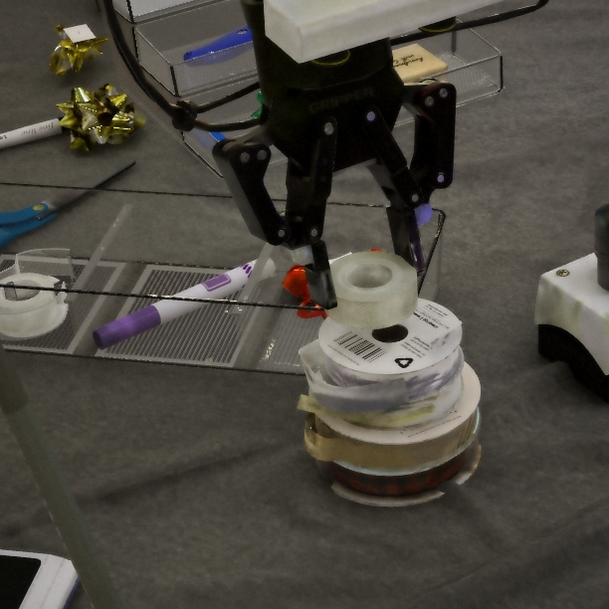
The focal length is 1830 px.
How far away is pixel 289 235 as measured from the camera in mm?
984

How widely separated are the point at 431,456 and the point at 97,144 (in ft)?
1.709

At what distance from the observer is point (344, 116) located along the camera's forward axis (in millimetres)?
985

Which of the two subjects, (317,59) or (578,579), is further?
(578,579)

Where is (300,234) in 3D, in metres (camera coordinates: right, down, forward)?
(-0.002, -0.038, 0.992)

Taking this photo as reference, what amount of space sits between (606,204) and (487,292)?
5.89 inches

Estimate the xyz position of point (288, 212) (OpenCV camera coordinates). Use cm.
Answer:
(-0.9, -5.1, 100.6)

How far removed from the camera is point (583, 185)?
133.7cm

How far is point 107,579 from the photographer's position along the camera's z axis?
12.59 inches

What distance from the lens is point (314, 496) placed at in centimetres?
105.6

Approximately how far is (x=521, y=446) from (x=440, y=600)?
0.155 meters

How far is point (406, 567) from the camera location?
39.52 inches

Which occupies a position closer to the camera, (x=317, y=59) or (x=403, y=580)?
(x=317, y=59)

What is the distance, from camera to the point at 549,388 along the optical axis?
3.675 ft

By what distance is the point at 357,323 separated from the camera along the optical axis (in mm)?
1009

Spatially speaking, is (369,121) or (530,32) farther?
(530,32)

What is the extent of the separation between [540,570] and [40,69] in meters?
0.770
